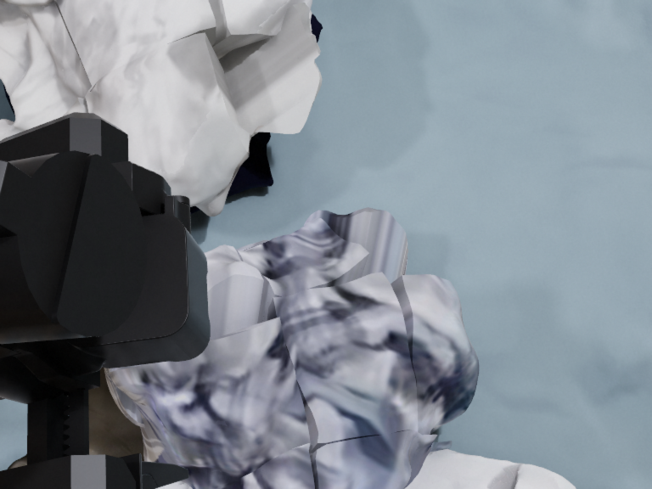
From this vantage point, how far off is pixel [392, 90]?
Depth: 1018 millimetres.
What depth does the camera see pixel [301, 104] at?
Somewhere near 865 millimetres.
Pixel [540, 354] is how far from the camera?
946 millimetres or so.
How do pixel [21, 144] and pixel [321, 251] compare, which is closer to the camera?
Pixel [21, 144] sits closer.
